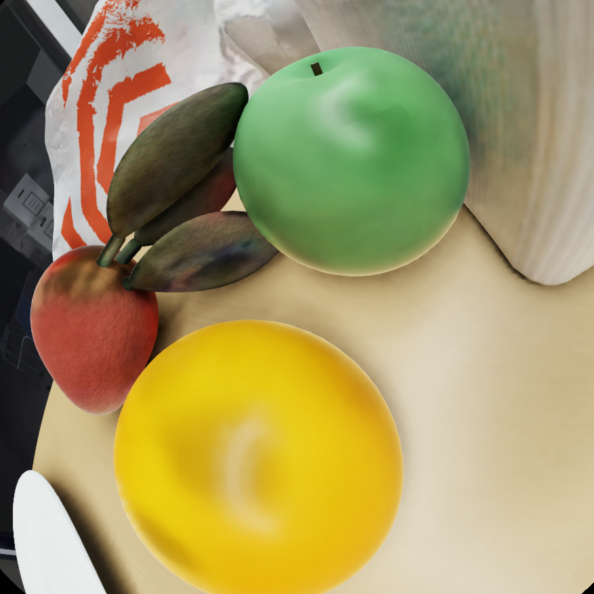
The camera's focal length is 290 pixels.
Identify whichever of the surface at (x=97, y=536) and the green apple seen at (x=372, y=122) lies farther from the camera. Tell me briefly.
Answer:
I'd go with the surface at (x=97, y=536).
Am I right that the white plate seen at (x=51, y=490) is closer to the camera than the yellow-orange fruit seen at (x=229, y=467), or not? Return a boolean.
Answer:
false
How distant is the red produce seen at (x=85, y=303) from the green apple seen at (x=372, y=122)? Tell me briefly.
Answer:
roughly 12.2 cm
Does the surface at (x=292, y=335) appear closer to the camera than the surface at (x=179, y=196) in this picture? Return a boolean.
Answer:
true
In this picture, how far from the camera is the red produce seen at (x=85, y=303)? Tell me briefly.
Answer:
The depth is 9.8 cm.
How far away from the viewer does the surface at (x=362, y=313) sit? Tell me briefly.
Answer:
It's about 11.0 cm away.
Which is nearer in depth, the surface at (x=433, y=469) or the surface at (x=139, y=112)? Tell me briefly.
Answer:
The nearer one is the surface at (x=433, y=469).
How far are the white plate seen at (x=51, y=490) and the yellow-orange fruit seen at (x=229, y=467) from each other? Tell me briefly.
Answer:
Roughly 19.2 cm in a straight line.
